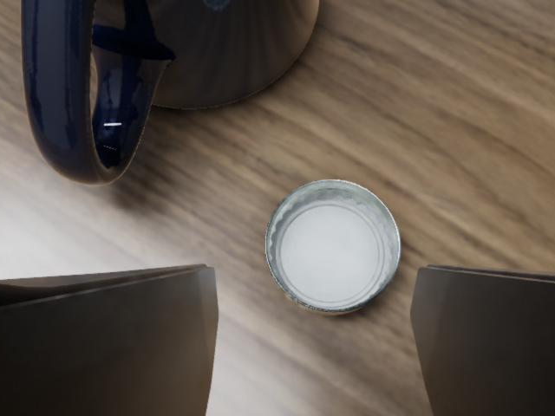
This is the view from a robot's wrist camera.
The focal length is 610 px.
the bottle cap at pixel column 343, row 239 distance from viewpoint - 182 millimetres
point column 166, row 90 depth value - 182 millimetres
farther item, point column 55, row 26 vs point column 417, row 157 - point column 417, row 157
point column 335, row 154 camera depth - 192 millimetres
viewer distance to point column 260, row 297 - 180 millimetres
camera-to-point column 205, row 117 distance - 195 millimetres
